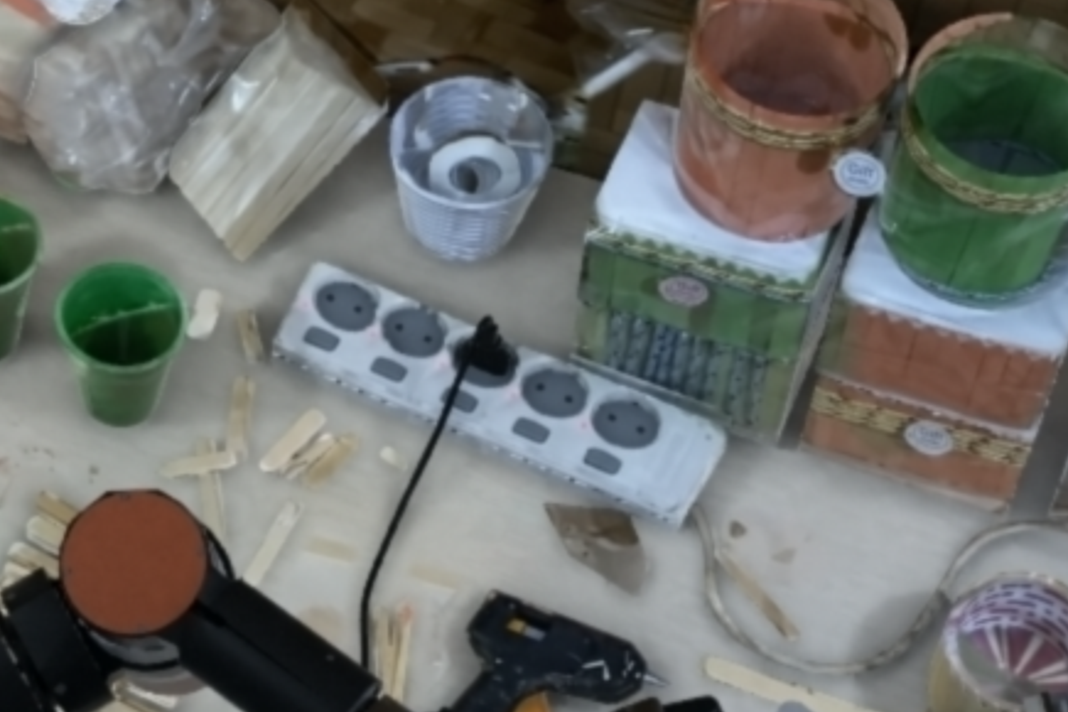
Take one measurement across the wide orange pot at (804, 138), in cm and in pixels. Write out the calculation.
Real span: about 10.2 cm
Opposite edges: (682, 82), (886, 113)
Apparent span = sqrt((886 - 682)^2 + (113 - 82)^2) = 206 px
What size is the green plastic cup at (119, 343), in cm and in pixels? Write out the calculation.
Real span: about 6.7 cm
Opposite edges: (71, 361), (188, 319)
Apparent span = sqrt((188 - 71)^2 + (361 - 319)^2) = 124 px
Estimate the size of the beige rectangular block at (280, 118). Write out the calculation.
Real span: about 12.7 cm
Opposite edges: (196, 208), (350, 45)
Apparent span = sqrt((350 - 196)^2 + (208 - 45)^2) = 224 px
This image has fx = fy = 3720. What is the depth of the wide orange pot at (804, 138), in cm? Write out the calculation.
Depth = focal length * real span / apparent span = 3720 * 10.2 / 206 = 184.2 cm
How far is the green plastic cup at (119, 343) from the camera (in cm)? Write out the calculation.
Depth = focal length * real span / apparent span = 3720 * 6.7 / 124 = 201.0 cm
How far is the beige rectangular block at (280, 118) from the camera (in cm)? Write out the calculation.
Depth = focal length * real span / apparent span = 3720 * 12.7 / 224 = 210.9 cm
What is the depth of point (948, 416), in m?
1.96
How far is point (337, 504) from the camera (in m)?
2.03
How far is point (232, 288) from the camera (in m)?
2.11
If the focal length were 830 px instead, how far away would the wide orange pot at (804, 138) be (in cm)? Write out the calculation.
Depth = focal length * real span / apparent span = 830 * 10.2 / 206 = 41.1 cm
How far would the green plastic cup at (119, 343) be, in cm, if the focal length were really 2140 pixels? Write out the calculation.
Depth = focal length * real span / apparent span = 2140 * 6.7 / 124 = 115.6 cm
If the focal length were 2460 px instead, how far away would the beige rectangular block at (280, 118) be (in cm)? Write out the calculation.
Depth = focal length * real span / apparent span = 2460 * 12.7 / 224 = 139.5 cm
